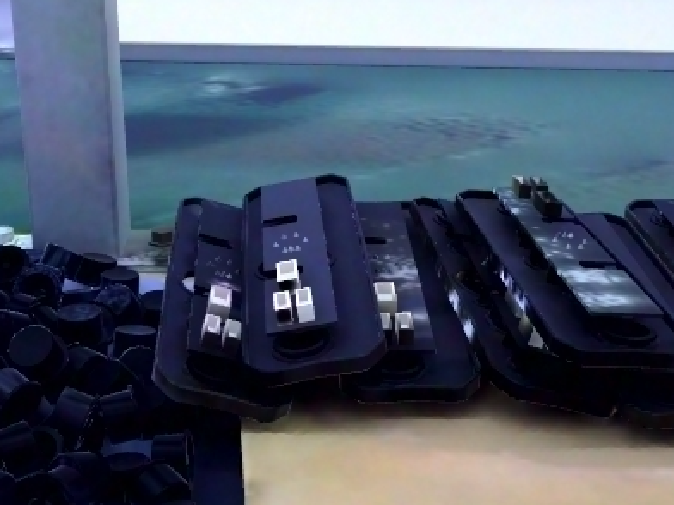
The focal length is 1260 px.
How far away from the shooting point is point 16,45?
0.567 meters

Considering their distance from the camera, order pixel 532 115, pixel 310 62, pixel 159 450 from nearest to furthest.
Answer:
1. pixel 159 450
2. pixel 532 115
3. pixel 310 62

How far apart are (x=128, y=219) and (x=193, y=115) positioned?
0.233 m

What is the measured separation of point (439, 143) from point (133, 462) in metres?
0.420

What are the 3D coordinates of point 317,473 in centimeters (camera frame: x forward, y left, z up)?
(41.1, 0.6, -7.2)

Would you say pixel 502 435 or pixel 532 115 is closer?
pixel 502 435

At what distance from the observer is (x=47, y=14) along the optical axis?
1.842 feet

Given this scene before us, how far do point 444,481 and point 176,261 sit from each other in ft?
0.566

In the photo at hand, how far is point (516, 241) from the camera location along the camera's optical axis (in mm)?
522

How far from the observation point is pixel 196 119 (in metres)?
0.845

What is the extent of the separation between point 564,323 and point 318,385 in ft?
0.305

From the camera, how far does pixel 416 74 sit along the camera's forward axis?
95.4 centimetres

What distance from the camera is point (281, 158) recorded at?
30.17 inches

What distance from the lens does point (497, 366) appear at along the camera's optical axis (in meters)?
0.444

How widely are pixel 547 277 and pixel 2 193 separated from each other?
36.0 cm

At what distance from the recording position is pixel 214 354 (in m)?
0.441

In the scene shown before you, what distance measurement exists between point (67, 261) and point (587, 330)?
0.244 metres

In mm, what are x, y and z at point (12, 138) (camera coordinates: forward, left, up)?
(807, 210, 74)

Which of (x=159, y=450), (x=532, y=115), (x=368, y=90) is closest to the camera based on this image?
(x=159, y=450)

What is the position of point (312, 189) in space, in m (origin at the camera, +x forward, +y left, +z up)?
(0.558, 0.011, 0.028)

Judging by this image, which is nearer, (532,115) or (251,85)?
(532,115)

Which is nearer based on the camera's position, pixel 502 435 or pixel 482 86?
pixel 502 435

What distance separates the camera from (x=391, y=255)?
52.9 centimetres
